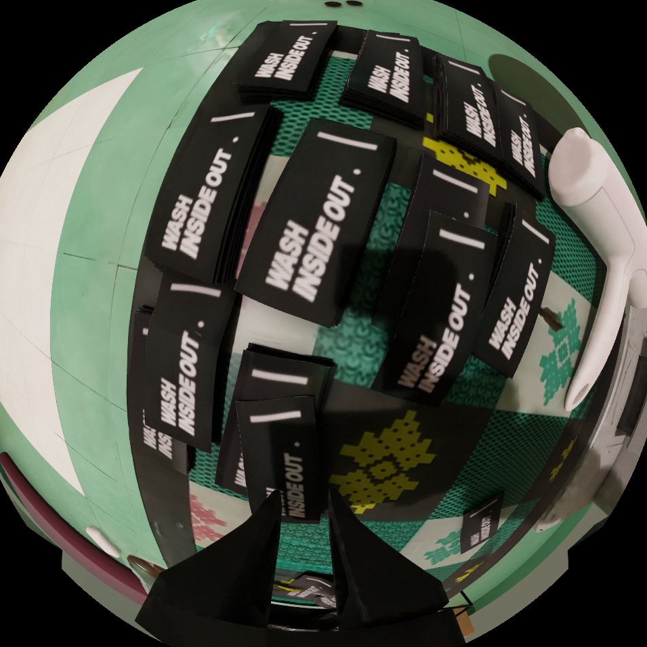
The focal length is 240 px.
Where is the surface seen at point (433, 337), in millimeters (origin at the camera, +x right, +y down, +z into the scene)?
(47, 6, 95)

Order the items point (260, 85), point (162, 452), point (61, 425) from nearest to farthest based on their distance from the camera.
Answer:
point (260, 85) → point (162, 452) → point (61, 425)

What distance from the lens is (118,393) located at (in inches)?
14.33

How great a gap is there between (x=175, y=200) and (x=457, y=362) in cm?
14.9

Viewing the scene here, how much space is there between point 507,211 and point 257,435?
6.86 inches

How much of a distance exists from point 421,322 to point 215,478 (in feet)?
0.435

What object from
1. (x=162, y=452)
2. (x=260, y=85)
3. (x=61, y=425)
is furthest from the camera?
(x=61, y=425)

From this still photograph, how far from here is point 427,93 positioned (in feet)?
0.293

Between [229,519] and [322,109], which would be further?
[229,519]

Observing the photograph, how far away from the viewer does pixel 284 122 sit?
92 mm

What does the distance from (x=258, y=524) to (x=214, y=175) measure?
140 millimetres

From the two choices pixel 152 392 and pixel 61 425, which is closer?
pixel 152 392

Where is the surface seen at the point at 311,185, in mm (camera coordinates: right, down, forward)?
(-5, -56, 87)

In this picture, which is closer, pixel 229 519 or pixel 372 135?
pixel 372 135

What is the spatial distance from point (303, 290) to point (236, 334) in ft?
0.124

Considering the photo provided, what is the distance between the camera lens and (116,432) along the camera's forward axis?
37.5 cm

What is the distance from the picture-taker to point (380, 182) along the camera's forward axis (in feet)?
0.283

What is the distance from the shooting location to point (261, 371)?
0.318 feet

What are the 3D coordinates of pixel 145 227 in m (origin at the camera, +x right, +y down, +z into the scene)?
(-0.322, -0.178, 0.329)

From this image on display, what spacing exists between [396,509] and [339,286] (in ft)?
0.471

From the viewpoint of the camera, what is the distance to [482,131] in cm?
8.3

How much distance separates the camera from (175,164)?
0.301 feet

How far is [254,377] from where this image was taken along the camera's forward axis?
9.7 centimetres
